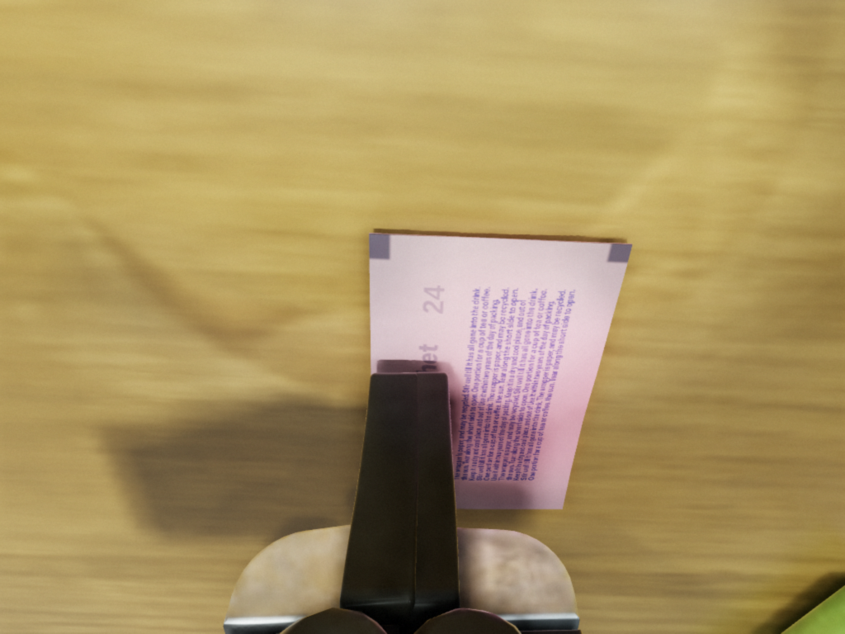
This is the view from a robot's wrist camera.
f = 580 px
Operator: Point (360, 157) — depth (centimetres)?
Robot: 7.5 cm
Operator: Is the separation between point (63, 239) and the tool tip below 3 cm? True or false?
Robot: false
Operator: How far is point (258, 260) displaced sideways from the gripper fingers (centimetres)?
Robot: 2.1 cm left
